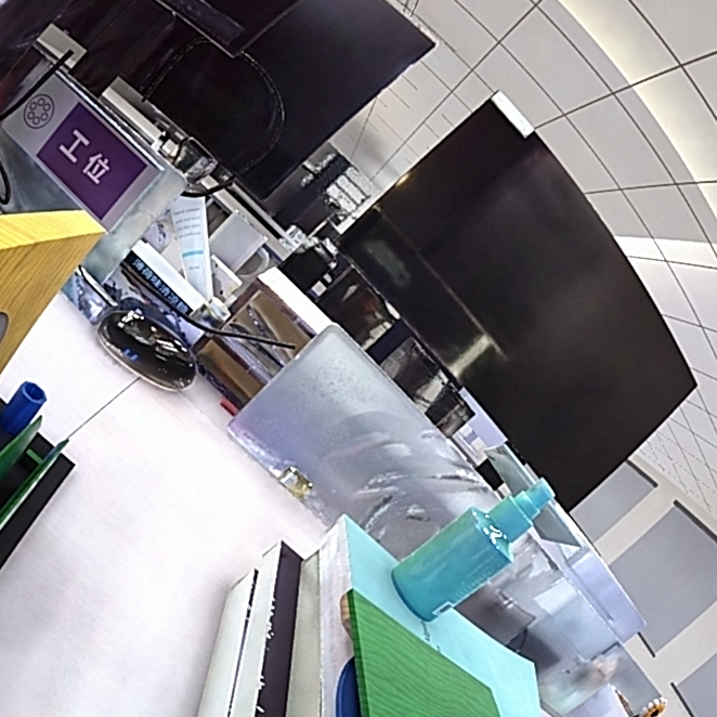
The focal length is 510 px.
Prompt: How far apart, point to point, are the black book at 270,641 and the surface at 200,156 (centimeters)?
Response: Somewhere around 59 cm.

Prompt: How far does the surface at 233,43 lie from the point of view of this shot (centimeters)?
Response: 35 cm.

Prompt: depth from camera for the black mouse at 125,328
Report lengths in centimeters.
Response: It's about 44 cm away.

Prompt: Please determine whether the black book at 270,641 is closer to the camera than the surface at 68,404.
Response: Yes.

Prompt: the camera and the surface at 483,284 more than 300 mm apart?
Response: Yes.

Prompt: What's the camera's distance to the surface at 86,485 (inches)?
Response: Maybe 11 in.

